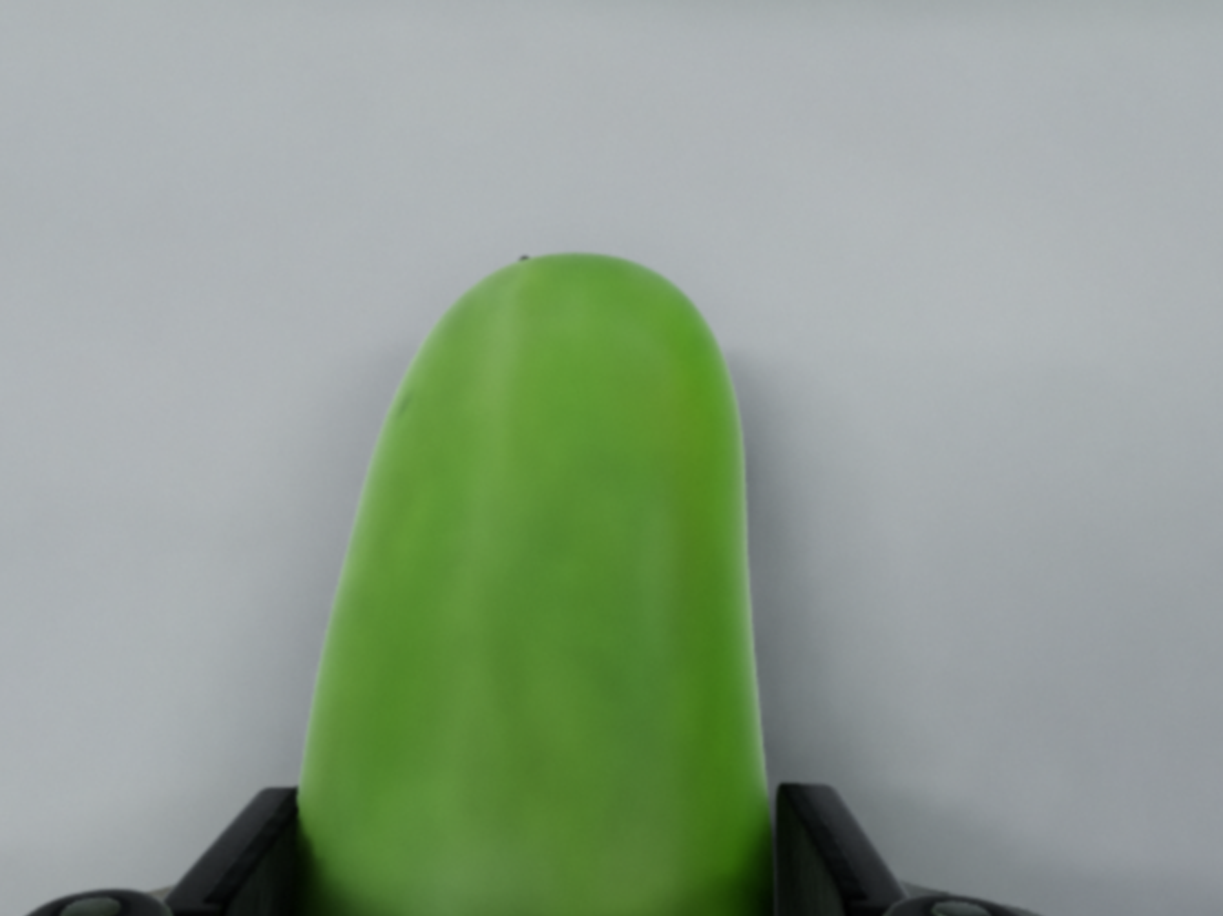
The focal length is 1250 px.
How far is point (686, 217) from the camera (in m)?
0.223
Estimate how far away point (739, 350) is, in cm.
20.6
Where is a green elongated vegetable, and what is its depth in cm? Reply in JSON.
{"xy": [500, 775], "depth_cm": 11.7}
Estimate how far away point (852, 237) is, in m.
0.220
